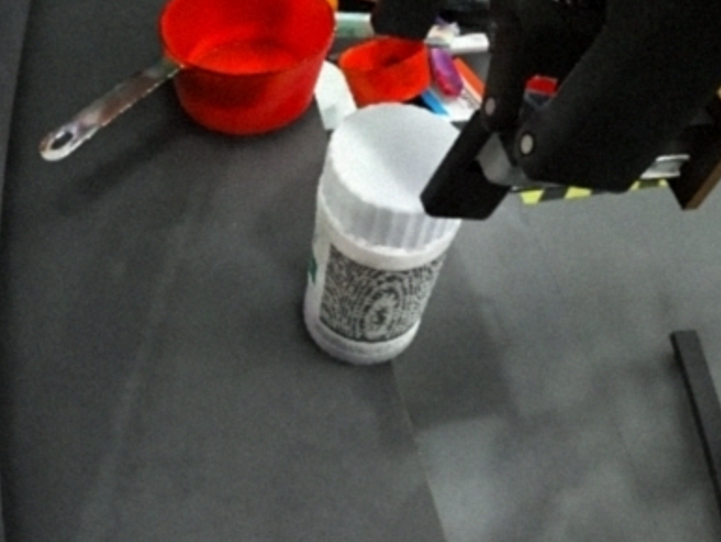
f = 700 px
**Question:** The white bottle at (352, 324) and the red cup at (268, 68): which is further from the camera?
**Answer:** The red cup.

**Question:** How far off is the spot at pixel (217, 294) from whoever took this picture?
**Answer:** 320 mm.

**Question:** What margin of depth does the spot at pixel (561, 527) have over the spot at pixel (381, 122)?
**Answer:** 882 mm.

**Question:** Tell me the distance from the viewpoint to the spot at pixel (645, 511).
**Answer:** 1148 mm.

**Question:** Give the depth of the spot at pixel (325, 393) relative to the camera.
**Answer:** 300 mm.

